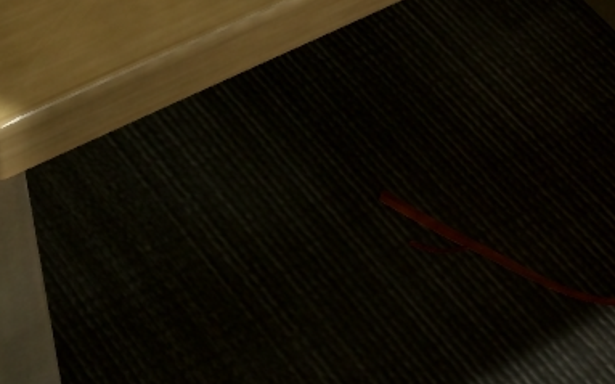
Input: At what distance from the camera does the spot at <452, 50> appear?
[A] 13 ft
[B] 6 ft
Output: [B] 6 ft
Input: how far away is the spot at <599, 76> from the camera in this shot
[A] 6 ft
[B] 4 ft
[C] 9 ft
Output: [A] 6 ft
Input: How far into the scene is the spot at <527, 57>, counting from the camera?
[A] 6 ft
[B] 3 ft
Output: [A] 6 ft
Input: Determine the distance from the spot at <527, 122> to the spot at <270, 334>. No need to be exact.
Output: 1 ft
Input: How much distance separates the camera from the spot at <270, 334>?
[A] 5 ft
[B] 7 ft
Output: [A] 5 ft
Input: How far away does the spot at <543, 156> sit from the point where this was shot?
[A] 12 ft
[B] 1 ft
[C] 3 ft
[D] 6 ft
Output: [D] 6 ft
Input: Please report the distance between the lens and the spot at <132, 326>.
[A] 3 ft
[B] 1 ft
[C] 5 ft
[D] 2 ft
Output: [C] 5 ft
